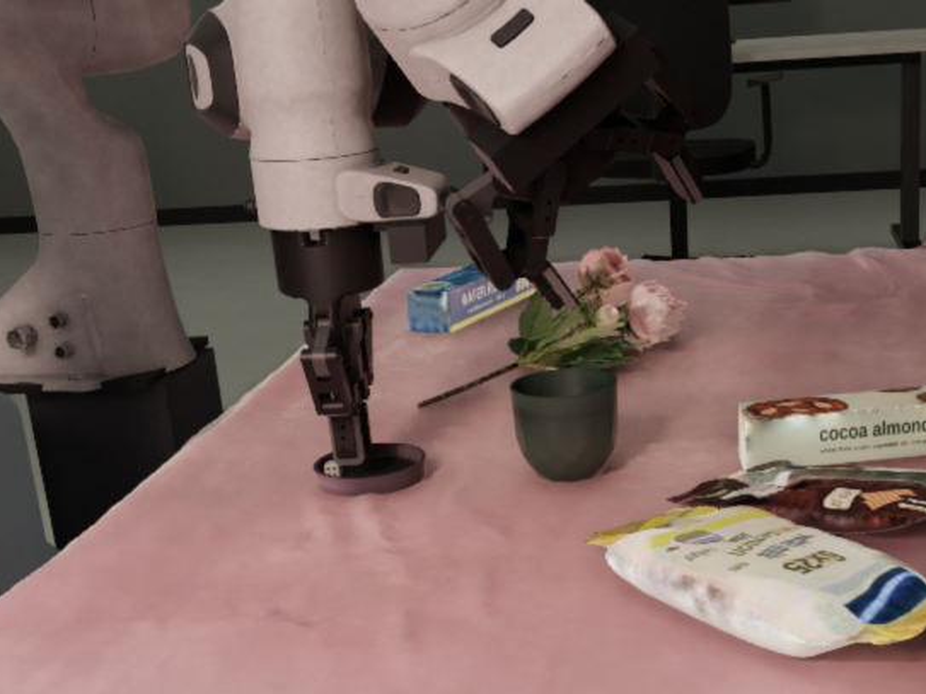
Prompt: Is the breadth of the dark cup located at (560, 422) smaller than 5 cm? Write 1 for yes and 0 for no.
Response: 0

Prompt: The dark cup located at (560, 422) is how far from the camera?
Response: About 104.1 cm.

